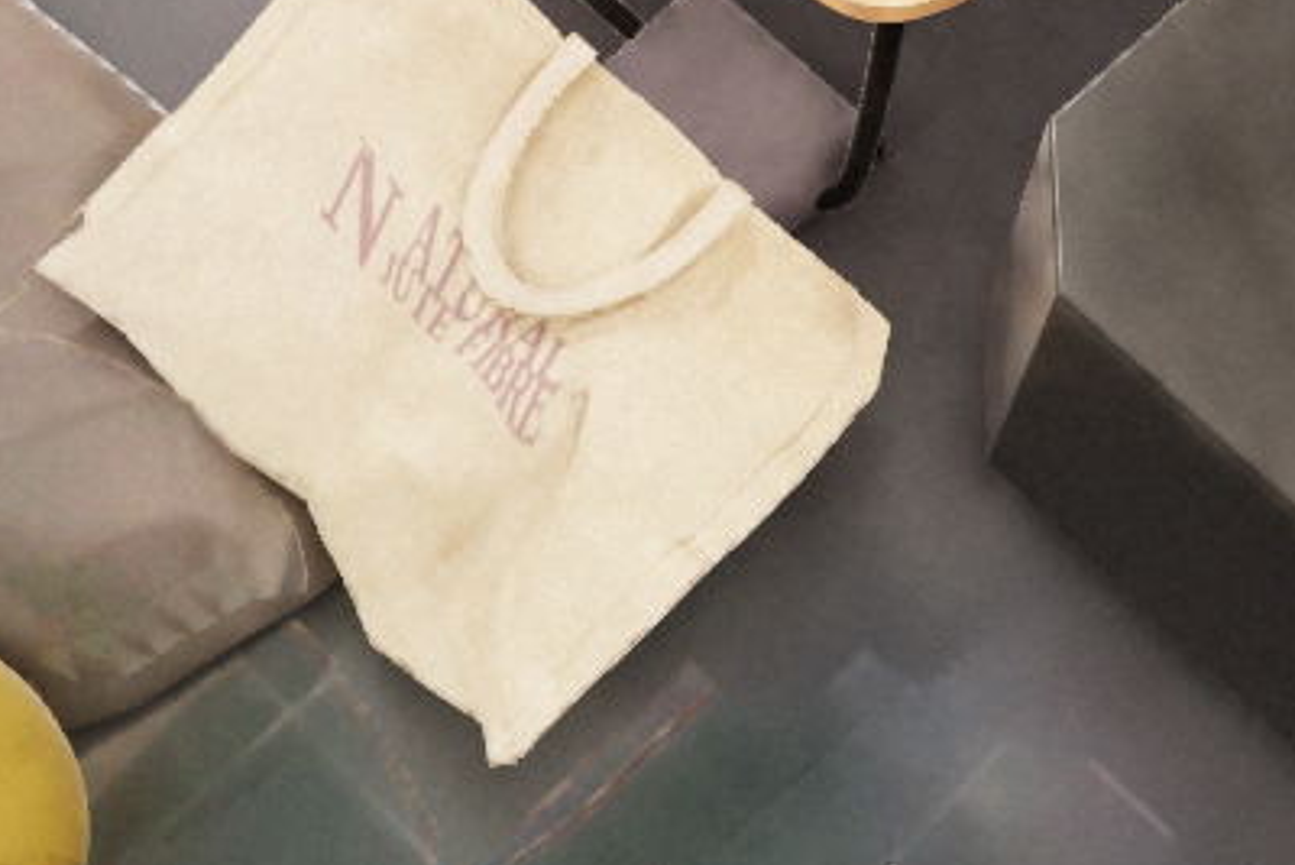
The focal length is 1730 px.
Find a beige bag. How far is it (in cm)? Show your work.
Position in the image: (386, 254)
Edges: (214, 70), (710, 566)
Apparent size = sqrt((710 - 214)**2 + (566 - 70)**2) = 701 px
True size ~ 35.0 cm
Distance from the camera = focal length * true size / apparent size = 1730 * 35.0 / 701 = 86.4 cm
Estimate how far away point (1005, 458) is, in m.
0.92
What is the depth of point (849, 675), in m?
0.93
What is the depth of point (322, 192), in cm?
85.6
